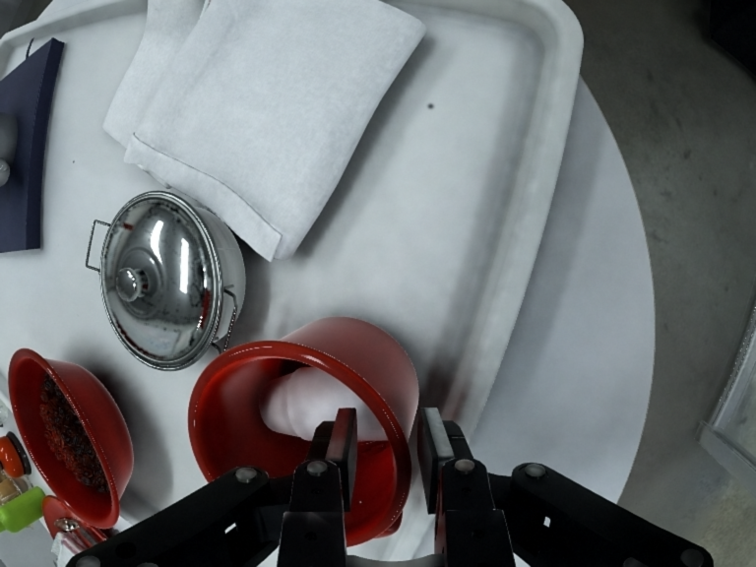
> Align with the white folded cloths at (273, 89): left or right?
left
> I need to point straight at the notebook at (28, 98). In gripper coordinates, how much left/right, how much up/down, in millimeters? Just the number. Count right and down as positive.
[-350, -225]
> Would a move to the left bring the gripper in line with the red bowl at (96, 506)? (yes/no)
Yes
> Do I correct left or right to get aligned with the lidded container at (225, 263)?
left
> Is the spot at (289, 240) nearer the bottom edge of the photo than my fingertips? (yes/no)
No
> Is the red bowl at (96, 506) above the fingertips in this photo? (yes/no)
No
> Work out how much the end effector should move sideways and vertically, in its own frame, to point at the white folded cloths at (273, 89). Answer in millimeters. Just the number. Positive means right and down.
[-57, -149]
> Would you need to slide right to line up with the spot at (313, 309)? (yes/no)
No
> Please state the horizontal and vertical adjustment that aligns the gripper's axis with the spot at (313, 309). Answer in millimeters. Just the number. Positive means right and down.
[-39, -33]
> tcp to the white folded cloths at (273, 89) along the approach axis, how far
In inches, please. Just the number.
2.1
